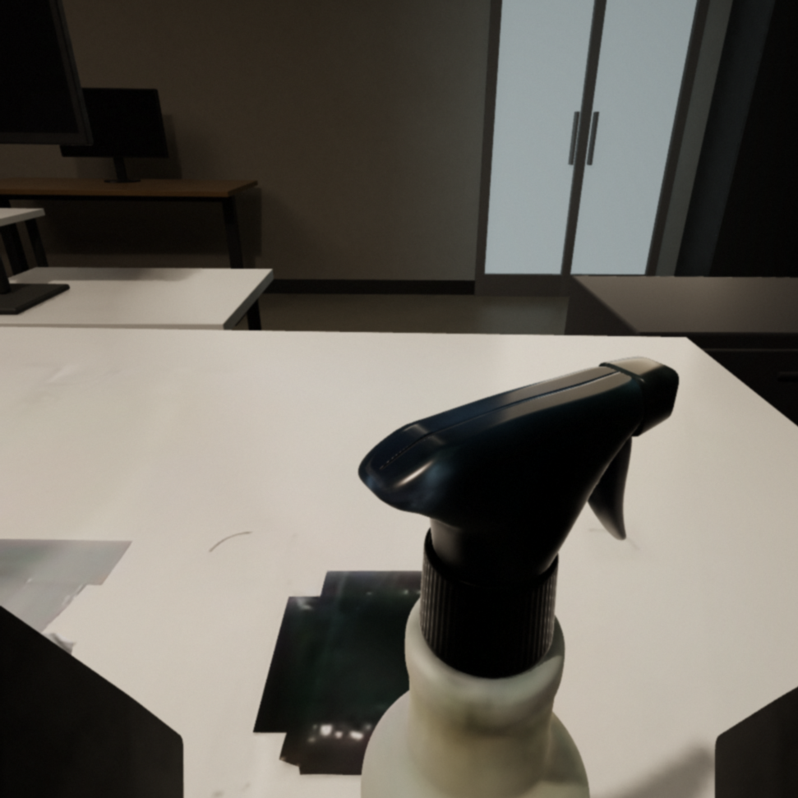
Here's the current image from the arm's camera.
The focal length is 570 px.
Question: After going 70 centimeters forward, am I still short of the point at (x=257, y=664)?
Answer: No

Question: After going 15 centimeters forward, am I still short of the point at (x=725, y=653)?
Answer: Yes

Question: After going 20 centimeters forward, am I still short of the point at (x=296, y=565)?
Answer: Yes

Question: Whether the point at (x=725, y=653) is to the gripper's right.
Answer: Yes

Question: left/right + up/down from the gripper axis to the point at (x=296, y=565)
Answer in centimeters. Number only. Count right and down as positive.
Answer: -9.9, 6.6

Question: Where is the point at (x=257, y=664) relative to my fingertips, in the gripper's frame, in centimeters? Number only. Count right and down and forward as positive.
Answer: -10.5, 10.6, 27.4

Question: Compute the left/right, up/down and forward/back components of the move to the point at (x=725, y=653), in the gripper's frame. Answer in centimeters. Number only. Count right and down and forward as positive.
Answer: 19.2, 10.5, 28.7

